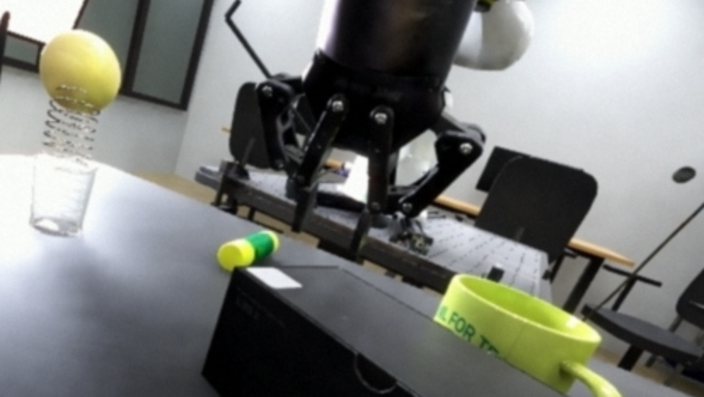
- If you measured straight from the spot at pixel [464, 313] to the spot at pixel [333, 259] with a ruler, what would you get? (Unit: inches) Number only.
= 14.5
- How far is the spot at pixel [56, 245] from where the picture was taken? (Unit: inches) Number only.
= 13.3
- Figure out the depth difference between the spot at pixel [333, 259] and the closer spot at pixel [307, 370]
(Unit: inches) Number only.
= 17.5
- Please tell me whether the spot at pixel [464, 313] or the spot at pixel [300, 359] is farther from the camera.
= spot at pixel [464, 313]
